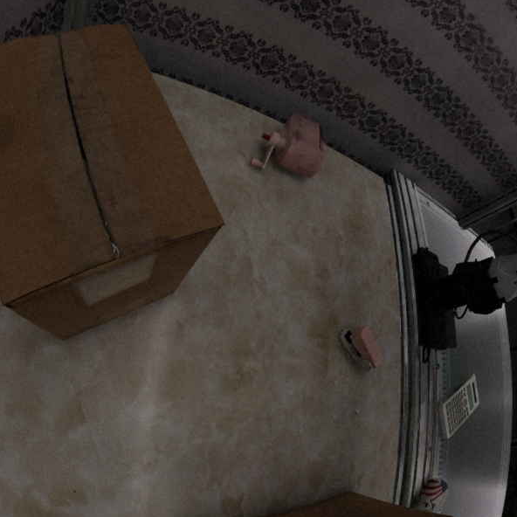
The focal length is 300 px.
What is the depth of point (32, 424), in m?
0.20
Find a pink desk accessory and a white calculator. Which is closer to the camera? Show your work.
Pink desk accessory: at (306, 153), depth ~ 41.1 cm
White calculator: at (458, 412), depth ~ 46.5 cm
Depths: 41.1 < 46.5
Closer to the camera: pink desk accessory
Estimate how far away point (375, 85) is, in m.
0.45
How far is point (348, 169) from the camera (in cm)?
54.1
